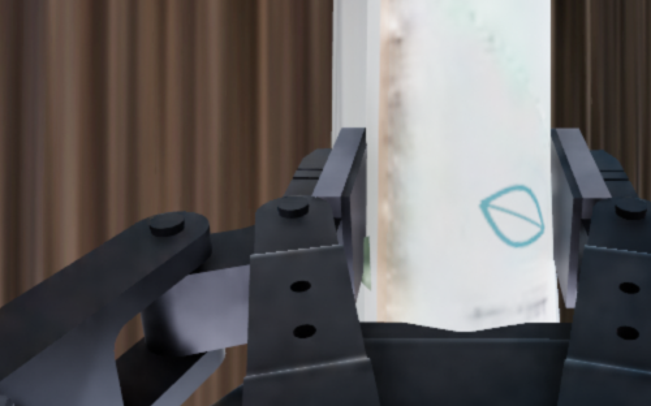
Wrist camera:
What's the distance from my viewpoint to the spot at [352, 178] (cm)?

13.2 cm.

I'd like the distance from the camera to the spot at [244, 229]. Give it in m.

0.126 m.

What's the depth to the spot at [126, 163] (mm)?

720 mm.

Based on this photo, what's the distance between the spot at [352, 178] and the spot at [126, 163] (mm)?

618 mm.

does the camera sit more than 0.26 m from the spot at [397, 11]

No.

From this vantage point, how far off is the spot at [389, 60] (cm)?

13.5 cm.

